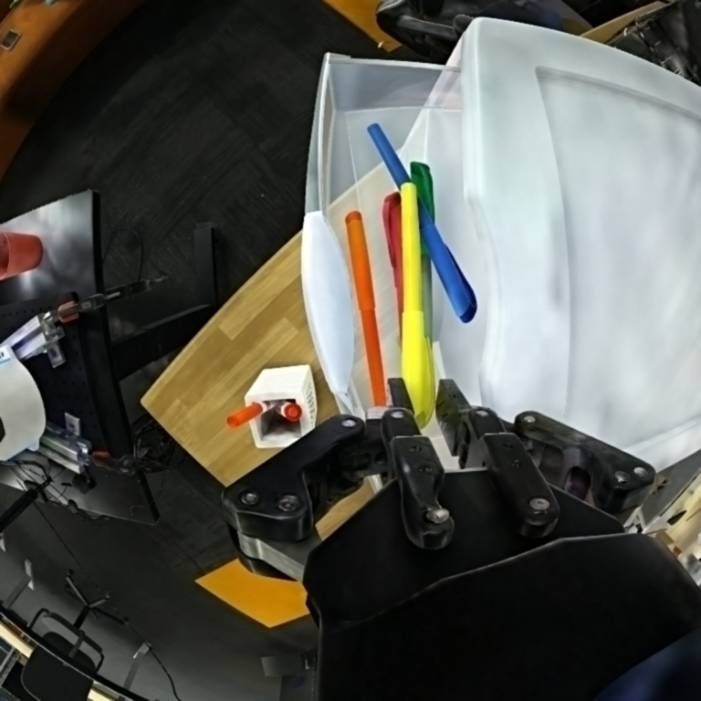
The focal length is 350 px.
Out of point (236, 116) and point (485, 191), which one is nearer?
point (485, 191)

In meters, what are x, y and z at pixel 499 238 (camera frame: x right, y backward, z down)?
(0.061, -0.126, -0.045)

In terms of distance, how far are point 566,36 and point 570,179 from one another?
0.277 ft

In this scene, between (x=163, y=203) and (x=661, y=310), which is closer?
(x=661, y=310)

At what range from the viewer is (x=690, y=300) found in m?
0.137

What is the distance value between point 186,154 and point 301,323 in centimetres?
106.1

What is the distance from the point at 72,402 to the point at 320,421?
1.393 feet

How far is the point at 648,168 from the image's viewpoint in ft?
0.388

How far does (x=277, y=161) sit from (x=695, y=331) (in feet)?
4.004

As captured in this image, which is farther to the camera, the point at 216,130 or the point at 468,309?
the point at 216,130

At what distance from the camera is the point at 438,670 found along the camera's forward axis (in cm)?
2.6

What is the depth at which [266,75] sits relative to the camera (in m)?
0.965

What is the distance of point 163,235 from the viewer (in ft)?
3.654

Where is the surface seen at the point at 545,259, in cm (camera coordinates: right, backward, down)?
(8.3, -12.8, -3.9)

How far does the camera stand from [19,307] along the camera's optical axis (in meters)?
0.396

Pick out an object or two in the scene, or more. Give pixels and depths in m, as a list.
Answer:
- blue marker (375, 129): 0.179 m
- yellow marker (409, 297): 0.168 m
- orange marker (367, 318): 0.209 m

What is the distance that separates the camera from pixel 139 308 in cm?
118.0

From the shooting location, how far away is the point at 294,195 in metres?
1.094
